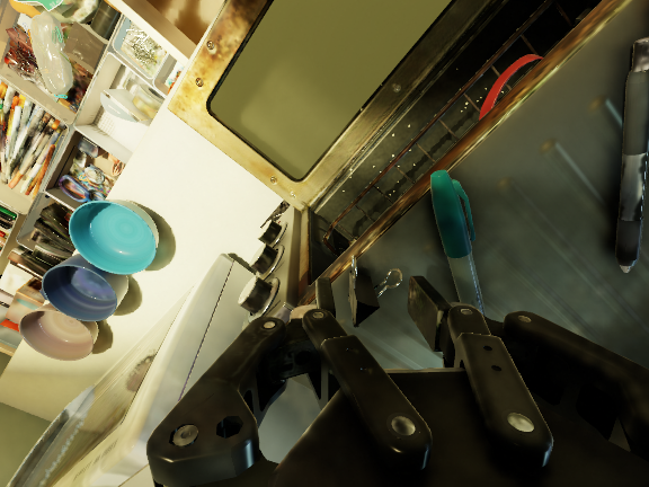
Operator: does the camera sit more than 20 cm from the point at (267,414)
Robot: Yes.
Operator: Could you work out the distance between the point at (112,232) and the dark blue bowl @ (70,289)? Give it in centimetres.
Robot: 13.6 cm.
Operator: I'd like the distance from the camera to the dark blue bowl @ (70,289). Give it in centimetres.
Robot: 48.8 cm.
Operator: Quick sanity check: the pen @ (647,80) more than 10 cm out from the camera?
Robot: Yes.
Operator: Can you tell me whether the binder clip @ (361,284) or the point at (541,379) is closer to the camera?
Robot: The point at (541,379).
